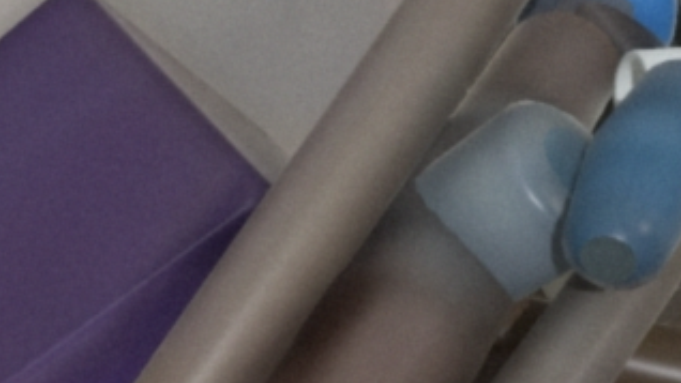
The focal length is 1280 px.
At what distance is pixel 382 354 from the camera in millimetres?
224

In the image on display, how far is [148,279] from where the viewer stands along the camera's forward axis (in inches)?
9.42

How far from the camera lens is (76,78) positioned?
0.877 ft

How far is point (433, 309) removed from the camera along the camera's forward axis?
0.758ft

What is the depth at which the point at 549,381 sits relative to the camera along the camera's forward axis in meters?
0.234

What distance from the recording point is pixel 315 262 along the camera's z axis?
0.758ft

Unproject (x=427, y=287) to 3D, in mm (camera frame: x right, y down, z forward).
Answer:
(15, 17, 233)

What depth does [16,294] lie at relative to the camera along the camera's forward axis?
24.8 centimetres

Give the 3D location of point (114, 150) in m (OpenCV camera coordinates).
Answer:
(-0.045, -0.008, 0.255)

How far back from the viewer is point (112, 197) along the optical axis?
0.821ft
